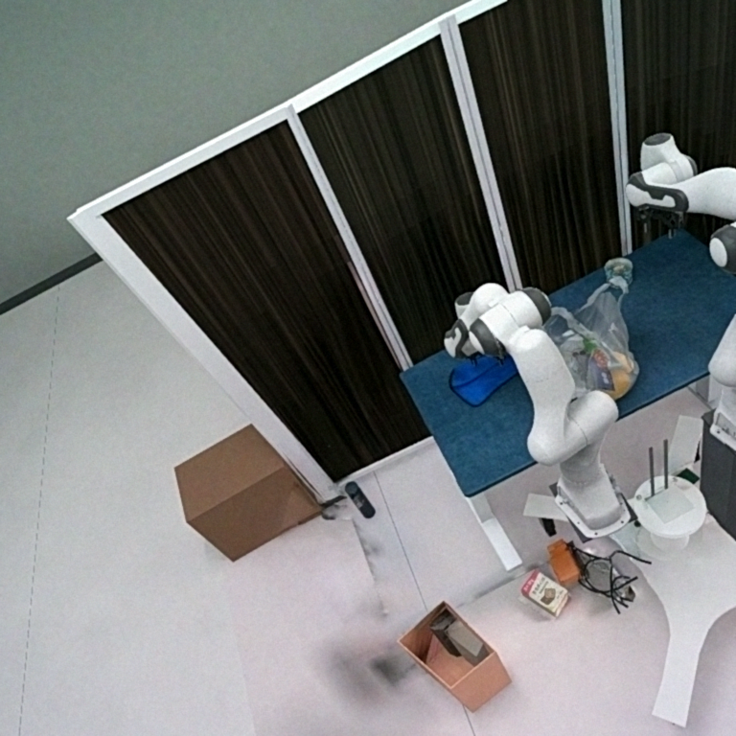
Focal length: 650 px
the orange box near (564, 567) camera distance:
2.46m.
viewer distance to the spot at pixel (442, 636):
2.29m.
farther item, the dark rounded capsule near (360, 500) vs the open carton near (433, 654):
The dark rounded capsule.
